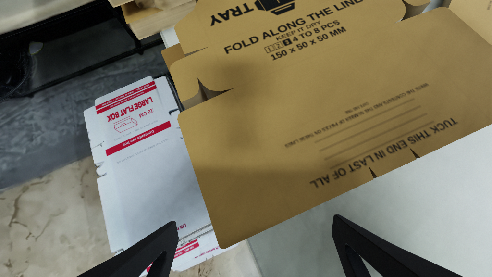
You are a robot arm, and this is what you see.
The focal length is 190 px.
How far would the fingers have to move in a straight line to touch the surface at x=376, y=274?
about 168 mm
How far would the fingers have to move in a straight line to touch the surface at x=436, y=17?
about 231 mm
How far would the fingers have to move in a straight line to touch the surface at x=240, y=201?
about 20 mm
